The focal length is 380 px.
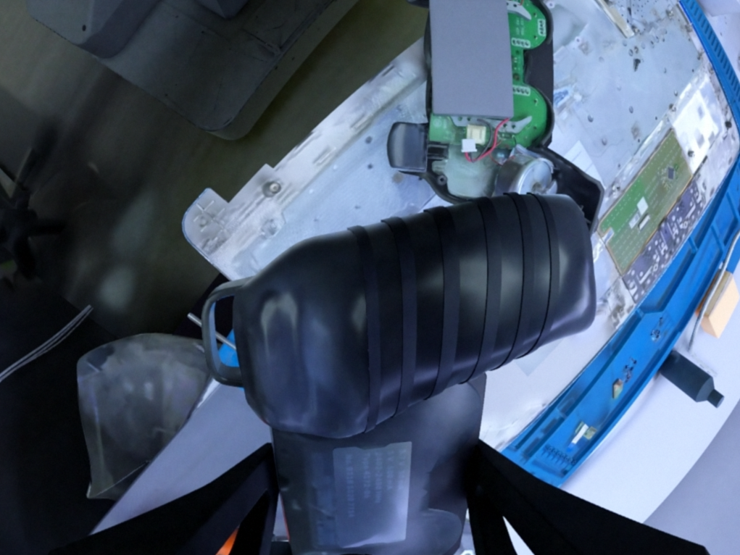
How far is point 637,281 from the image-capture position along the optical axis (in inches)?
8.79

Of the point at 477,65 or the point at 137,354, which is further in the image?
the point at 137,354

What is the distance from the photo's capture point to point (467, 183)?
0.166 metres

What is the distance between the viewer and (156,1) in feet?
1.595

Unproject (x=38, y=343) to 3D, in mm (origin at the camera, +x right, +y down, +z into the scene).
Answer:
(-768, 152, 643)

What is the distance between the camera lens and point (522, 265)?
0.227 feet

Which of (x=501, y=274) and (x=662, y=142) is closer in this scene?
(x=501, y=274)

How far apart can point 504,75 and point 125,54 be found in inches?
27.66

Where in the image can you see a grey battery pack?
(485, 37)

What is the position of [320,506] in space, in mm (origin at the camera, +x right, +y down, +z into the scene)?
(-13, 60, 88)

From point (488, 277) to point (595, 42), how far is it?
0.699 ft

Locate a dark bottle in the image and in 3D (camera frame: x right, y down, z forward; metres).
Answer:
[702, 391], at (0.273, 0.094, 0.219)

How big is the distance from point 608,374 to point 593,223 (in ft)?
0.587

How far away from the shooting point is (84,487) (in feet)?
1.548

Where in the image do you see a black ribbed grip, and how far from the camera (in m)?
[386,296], 0.072 m

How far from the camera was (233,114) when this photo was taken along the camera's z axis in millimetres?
584

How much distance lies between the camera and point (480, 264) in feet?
0.235

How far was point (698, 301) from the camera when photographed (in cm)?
25.0

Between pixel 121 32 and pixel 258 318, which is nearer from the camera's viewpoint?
pixel 258 318
